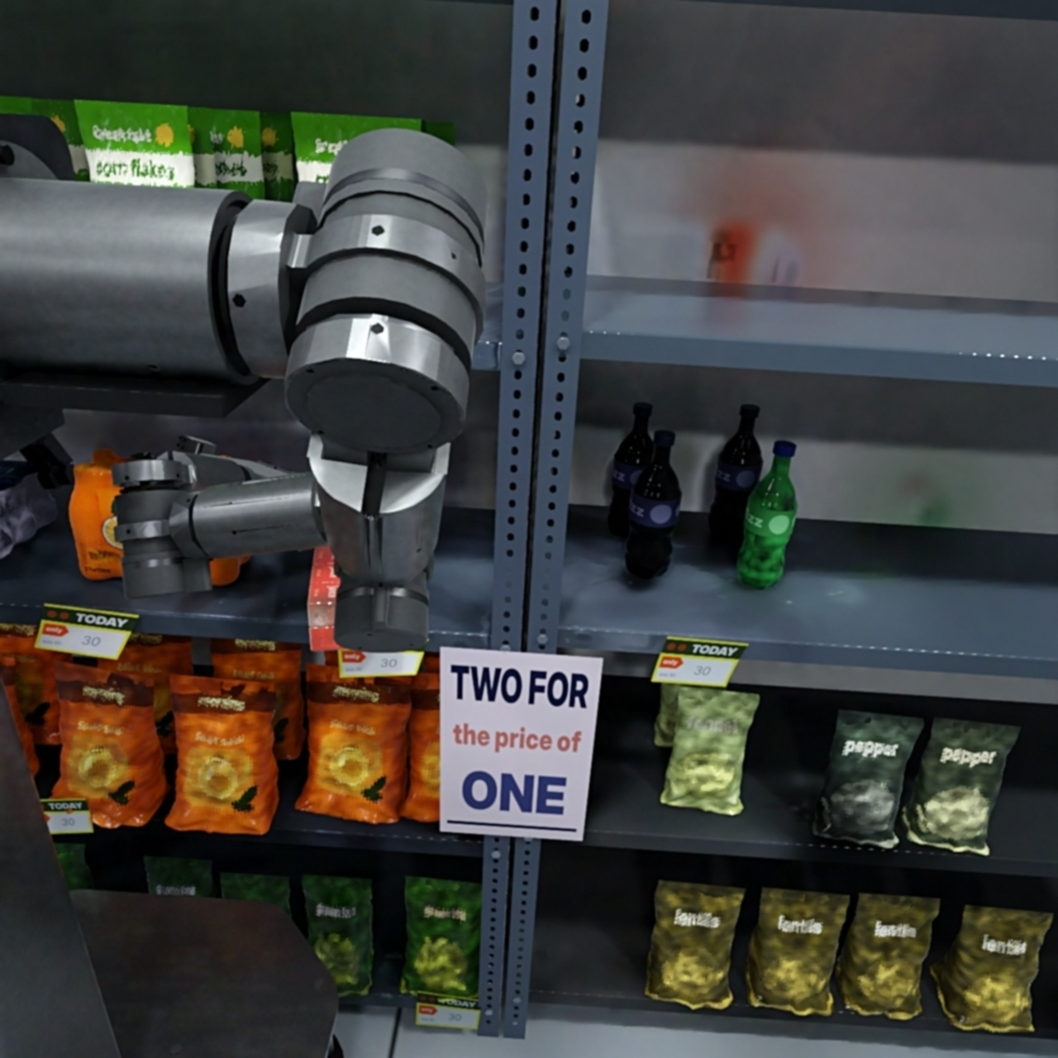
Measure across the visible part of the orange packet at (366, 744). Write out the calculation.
True size ~ 15.2 cm
Edge pixels: (308, 740), (405, 748)
Apparent size = sqrt((405 - 308)**2 + (748 - 740)**2) = 97 px
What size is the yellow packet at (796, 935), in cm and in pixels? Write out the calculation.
True size ~ 21.3 cm
Edge pixels: (786, 1010), (803, 891)
Apparent size = sqrt((803 - 786)**2 + (1010 - 891)**2) = 120 px
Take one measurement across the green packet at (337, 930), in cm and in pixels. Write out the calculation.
True size ~ 21.2 cm
Edge pixels: (337, 877), (339, 996)
Apparent size = sqrt((339 - 337)**2 + (996 - 877)**2) = 119 px
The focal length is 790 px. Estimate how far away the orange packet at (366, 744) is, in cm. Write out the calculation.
Depth = focal length * true size / apparent size = 790 * 15.2 / 97 = 123.8 cm
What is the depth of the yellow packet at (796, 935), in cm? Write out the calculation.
Depth = focal length * true size / apparent size = 790 * 21.3 / 120 = 140.2 cm
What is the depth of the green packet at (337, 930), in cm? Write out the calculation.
Depth = focal length * true size / apparent size = 790 * 21.2 / 119 = 140.7 cm
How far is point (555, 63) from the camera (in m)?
1.064
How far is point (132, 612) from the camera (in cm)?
102.6
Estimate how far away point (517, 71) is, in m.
0.732
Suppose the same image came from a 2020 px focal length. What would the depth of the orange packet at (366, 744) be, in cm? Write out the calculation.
Depth = focal length * true size / apparent size = 2020 * 15.2 / 97 = 316.5 cm
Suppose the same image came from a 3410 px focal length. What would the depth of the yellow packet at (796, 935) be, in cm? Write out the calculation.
Depth = focal length * true size / apparent size = 3410 * 21.3 / 120 = 605.3 cm
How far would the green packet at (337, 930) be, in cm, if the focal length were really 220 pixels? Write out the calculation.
Depth = focal length * true size / apparent size = 220 * 21.2 / 119 = 39.2 cm
